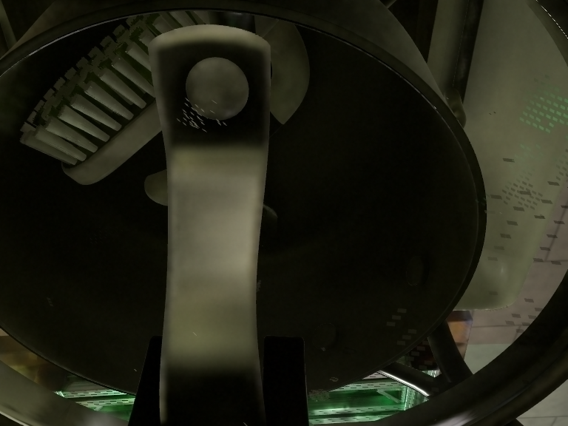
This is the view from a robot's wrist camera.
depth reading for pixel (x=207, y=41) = 7.3 centimeters
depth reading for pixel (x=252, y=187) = 8.0 centimeters
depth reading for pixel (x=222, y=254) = 7.5 centimeters
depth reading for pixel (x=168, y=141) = 8.1 centimeters
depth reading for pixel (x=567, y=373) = 12.9 centimeters
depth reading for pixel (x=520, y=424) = 21.1 centimeters
